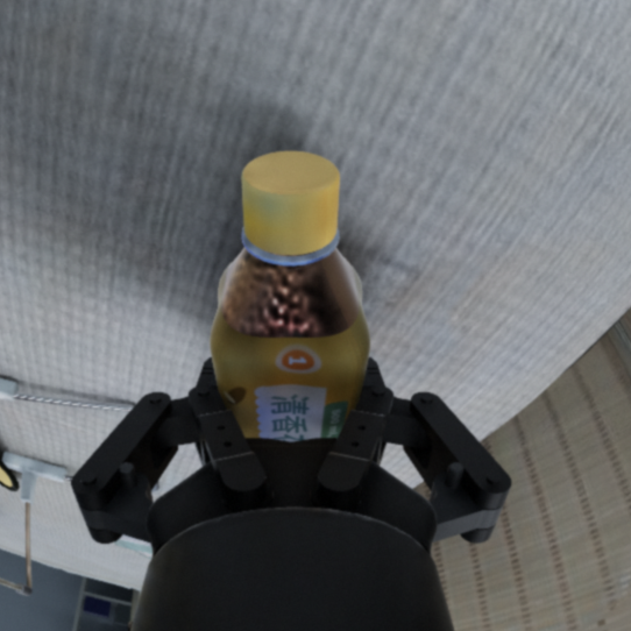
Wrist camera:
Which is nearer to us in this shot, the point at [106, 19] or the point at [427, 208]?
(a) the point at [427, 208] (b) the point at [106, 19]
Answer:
b
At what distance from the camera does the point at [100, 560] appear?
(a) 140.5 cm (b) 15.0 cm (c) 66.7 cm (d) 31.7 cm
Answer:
c
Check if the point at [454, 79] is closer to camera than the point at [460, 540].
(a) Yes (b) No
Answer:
a
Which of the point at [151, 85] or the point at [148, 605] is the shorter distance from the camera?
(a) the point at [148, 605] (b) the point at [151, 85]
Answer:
a
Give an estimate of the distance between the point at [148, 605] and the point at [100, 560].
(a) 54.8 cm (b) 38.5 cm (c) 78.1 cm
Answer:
c
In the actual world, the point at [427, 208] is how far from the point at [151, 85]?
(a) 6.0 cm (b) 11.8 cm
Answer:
b
